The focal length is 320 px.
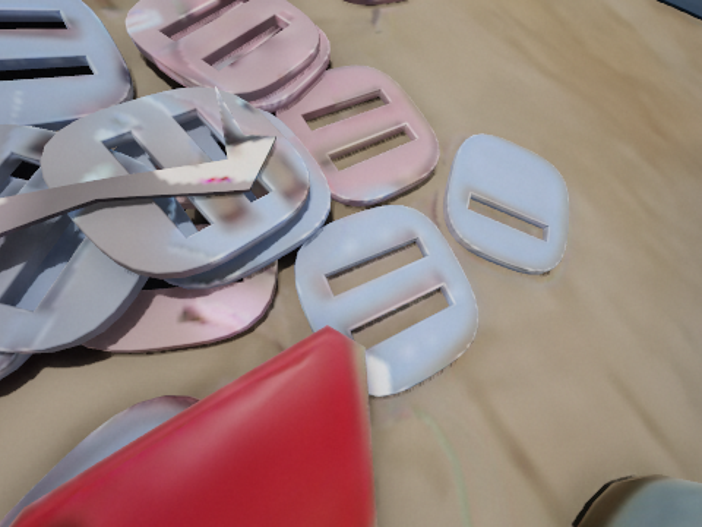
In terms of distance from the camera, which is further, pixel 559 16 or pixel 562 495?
pixel 559 16

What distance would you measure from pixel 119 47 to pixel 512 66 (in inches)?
4.96

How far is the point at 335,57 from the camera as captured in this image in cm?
10.4

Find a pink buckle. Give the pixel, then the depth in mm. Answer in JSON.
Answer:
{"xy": [282, 59], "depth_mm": 89}

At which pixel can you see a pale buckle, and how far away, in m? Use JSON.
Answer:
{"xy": [116, 236], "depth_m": 0.064}

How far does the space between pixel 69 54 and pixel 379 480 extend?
12.0 centimetres

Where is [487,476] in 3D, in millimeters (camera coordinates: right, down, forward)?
(32, 49, 71)

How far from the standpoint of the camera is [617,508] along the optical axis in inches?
2.45

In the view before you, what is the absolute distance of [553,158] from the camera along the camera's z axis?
4.09 inches

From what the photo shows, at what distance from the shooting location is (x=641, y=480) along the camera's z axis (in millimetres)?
66

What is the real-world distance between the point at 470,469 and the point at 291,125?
0.315ft

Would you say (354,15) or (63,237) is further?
(354,15)

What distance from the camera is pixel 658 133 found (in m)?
0.120

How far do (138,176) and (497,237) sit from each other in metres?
0.085

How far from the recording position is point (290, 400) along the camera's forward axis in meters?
0.052

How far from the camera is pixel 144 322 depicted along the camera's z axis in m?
0.069

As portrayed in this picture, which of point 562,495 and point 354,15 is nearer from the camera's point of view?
point 562,495

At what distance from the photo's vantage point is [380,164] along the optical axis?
8.9 cm

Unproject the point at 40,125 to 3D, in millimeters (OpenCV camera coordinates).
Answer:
(-64, -29, 78)

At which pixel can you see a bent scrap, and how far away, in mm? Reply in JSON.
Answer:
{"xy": [209, 180], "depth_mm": 70}
